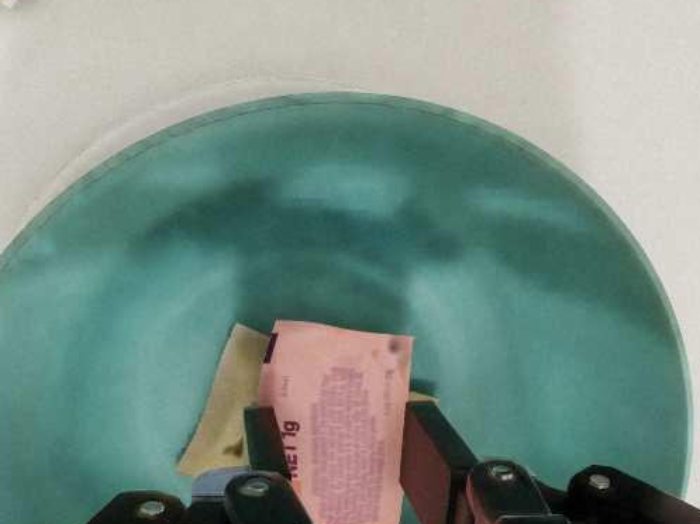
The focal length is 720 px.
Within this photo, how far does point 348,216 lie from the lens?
0.188m

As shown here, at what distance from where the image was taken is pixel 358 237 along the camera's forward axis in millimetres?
192

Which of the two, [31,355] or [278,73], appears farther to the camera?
[278,73]

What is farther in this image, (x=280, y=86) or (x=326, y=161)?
(x=280, y=86)

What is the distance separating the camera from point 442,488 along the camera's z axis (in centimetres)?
14.0

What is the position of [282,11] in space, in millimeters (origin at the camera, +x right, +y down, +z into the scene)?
(-17, -70, 194)

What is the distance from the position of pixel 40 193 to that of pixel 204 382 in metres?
0.070

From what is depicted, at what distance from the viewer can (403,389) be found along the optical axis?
0.168m

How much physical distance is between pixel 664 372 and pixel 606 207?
45mm

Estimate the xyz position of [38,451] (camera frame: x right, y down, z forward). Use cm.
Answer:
(-8.0, 4.8, 16.9)

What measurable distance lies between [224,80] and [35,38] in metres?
0.054

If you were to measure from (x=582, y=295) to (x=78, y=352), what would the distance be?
5.03 inches

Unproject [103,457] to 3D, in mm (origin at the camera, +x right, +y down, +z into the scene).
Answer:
(-68, 54, 187)

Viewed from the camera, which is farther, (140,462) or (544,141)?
(544,141)

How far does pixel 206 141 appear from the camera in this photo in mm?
136

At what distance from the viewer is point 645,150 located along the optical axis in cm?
22.4

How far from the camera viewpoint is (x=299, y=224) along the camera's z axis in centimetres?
18.8

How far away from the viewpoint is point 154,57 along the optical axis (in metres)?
0.189

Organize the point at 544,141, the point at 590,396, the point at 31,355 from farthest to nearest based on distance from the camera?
the point at 544,141
the point at 590,396
the point at 31,355

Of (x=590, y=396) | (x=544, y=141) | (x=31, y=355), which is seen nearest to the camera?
(x=31, y=355)

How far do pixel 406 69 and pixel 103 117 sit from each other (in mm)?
86

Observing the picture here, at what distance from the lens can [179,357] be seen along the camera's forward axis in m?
0.190

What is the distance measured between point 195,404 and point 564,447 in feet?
0.341
